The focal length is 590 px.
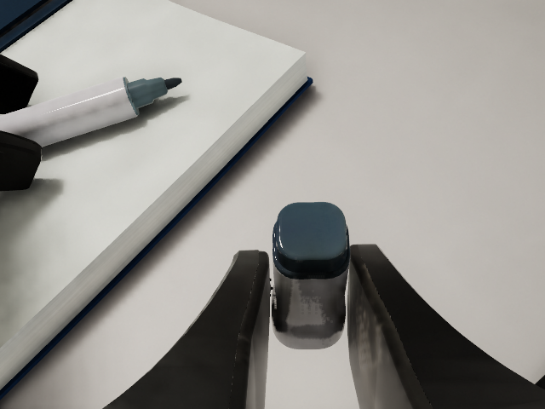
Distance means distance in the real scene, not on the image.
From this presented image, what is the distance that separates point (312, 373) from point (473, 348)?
12.0cm

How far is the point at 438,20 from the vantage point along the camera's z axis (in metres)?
0.284

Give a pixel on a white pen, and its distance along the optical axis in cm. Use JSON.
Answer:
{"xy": [77, 111], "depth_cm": 23.8}

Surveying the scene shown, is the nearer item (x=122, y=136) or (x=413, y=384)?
(x=413, y=384)

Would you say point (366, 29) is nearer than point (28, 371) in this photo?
No

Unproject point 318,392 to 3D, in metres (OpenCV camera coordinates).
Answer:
(0.015, 0.060, 0.190)

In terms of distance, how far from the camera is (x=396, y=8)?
294 millimetres

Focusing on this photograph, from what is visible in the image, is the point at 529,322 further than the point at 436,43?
No

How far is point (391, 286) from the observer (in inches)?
3.87

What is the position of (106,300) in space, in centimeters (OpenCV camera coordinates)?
(-6.2, 3.6, 22.2)

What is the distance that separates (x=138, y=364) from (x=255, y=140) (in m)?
0.103

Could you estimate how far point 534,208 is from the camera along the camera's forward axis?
0.711 feet

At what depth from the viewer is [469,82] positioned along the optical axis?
10.15 inches

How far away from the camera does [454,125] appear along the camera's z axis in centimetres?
24.5

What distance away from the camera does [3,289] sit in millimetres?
209

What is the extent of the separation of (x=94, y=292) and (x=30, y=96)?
0.097 m

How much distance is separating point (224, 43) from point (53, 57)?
0.086m

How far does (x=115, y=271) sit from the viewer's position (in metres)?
0.223
